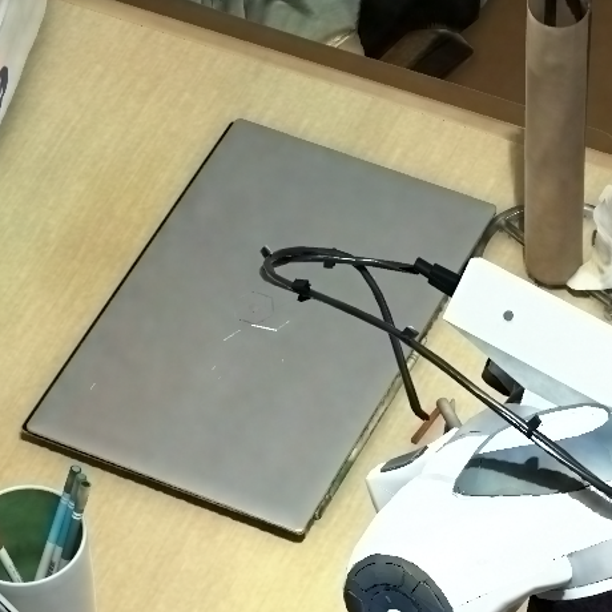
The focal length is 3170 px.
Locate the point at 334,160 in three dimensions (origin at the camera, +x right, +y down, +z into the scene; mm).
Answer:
(23, -115, 2506)

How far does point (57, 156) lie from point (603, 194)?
0.442 m

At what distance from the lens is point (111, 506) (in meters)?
2.322

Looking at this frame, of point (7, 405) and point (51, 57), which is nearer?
point (7, 405)

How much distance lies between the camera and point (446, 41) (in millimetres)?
3022

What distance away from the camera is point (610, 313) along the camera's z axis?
2.410m

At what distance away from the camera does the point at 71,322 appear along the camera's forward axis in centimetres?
243.5

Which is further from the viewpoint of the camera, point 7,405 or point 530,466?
point 7,405

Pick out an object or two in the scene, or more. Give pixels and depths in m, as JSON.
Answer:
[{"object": "curved metal holder", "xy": [551, 13], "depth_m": 2.256}, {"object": "tall brown cylinder", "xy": [563, 246], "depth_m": 2.394}]

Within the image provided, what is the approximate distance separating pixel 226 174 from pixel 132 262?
104 mm

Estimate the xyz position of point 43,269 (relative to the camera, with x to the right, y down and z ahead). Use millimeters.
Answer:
(-204, -28, 2471)

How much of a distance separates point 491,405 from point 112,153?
103.8 cm

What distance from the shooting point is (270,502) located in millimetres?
2293

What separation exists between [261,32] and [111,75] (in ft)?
0.604

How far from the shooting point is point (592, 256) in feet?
7.972

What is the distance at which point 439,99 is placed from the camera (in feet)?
8.756

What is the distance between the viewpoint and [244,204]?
2.479 meters

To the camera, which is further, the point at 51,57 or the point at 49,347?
the point at 51,57
